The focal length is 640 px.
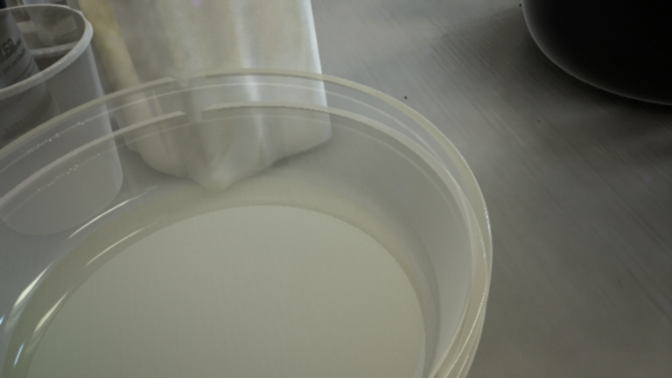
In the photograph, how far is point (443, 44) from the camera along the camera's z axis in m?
0.532

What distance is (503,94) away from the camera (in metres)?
0.467

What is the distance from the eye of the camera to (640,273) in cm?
33.0

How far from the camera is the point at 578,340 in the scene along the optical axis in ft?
1.000

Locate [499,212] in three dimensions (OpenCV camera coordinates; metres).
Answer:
(0.097, 0.014, 0.376)

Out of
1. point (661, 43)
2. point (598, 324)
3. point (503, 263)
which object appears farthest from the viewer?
point (661, 43)

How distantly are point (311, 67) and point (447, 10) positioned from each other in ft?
0.739

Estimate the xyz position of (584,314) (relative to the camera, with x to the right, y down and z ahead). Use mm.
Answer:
(123, 62, 315)

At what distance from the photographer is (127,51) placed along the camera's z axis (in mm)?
374

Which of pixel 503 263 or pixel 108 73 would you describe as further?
pixel 108 73

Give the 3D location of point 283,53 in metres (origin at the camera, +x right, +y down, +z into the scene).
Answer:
(-0.033, -0.083, 0.390)

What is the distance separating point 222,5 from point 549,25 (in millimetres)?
235

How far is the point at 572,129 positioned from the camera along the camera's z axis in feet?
1.400

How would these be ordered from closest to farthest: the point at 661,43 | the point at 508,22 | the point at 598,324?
the point at 598,324
the point at 661,43
the point at 508,22

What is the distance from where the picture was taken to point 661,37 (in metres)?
0.386

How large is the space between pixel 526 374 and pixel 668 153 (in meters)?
0.191

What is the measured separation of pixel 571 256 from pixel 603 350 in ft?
0.196

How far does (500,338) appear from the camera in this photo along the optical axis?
1.020 feet

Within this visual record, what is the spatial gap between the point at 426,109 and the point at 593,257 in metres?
0.171

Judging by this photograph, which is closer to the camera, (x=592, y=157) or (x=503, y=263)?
(x=503, y=263)

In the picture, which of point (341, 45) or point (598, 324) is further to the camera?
point (341, 45)

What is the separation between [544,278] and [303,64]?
0.193 metres

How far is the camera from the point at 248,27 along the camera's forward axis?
36.9 centimetres
